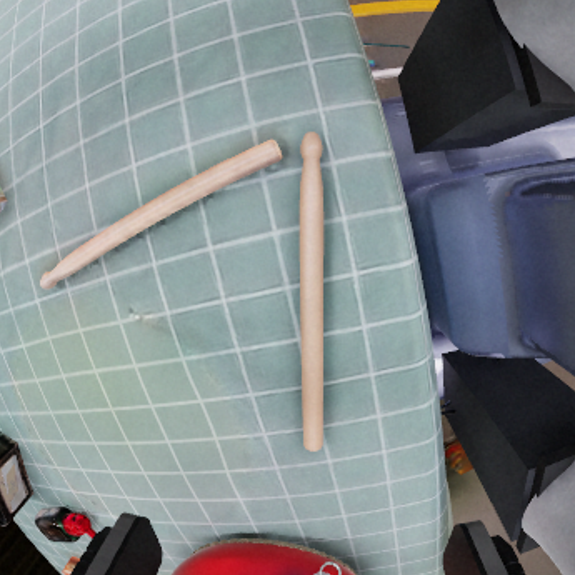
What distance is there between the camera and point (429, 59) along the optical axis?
0.34m

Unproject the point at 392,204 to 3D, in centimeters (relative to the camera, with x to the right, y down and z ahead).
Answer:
(7.1, -5.7, 22.1)

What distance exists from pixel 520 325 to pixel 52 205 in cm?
52.3

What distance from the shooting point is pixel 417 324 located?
0.781ft

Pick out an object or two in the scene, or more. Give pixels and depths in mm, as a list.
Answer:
- black bottle (50,530): 304 mm
- wooden drumstick (312,235): 216 mm

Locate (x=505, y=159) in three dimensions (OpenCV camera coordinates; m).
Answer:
(0.391, -0.239, 0.505)

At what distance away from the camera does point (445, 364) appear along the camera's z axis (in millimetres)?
558

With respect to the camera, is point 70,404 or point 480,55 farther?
point 70,404

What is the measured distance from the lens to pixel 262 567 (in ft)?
0.80

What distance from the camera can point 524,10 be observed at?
0.15m

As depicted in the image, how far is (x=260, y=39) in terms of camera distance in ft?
0.67

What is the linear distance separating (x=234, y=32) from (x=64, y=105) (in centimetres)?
16.0

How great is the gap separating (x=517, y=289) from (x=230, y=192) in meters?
0.34

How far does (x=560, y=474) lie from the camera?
0.776 ft

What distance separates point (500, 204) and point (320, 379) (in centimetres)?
29.4

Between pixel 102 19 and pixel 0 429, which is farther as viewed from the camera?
pixel 0 429

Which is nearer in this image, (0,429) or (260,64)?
(260,64)

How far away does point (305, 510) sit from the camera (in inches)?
11.26
